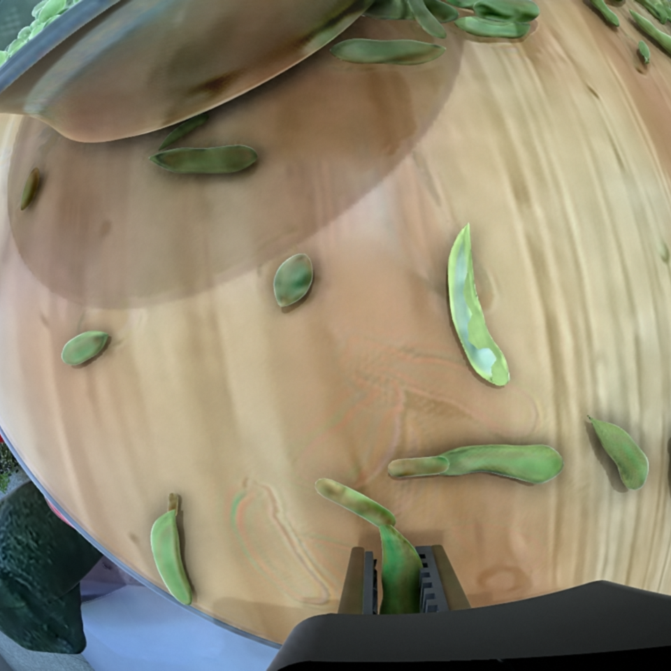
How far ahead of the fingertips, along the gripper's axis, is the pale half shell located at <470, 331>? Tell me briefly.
The pale half shell located at <470, 331>: 2.3 cm.
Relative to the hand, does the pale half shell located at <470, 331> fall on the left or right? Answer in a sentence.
I'm going with right.
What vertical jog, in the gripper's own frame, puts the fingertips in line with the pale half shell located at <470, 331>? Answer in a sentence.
Move 6.8 cm up.
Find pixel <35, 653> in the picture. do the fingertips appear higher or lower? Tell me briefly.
In the picture, the fingertips appear higher than pixel <35, 653>.
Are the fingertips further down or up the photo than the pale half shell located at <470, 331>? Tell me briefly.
The fingertips are further down in the photo.
